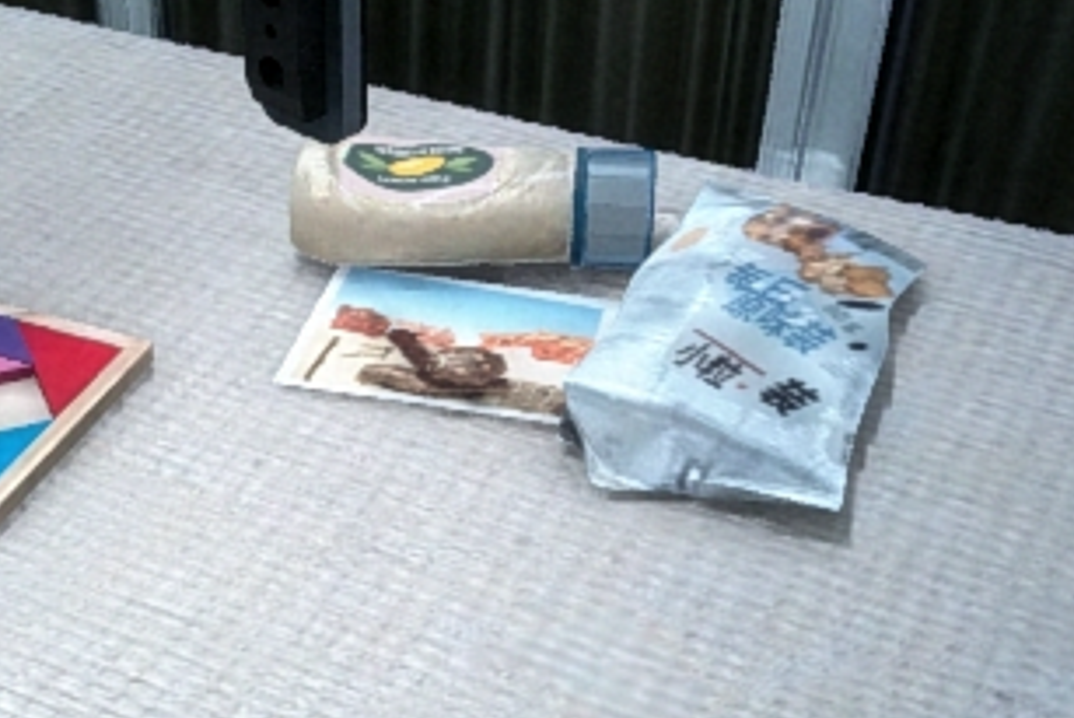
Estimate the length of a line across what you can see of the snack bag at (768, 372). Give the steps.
True size ≈ 9.9 cm
Edges: (615, 316), (863, 407)
Apparent size = sqrt((863 - 615)^2 + (407 - 316)^2) = 264 px
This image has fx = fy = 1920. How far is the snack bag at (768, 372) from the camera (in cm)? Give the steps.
Depth = focal length * true size / apparent size = 1920 * 9.9 / 264 = 72.0 cm
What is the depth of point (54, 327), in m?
0.78
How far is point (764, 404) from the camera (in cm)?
70.4
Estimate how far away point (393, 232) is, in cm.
79.8
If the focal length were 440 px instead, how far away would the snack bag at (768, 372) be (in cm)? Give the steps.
Depth = focal length * true size / apparent size = 440 * 9.9 / 264 = 16.5 cm
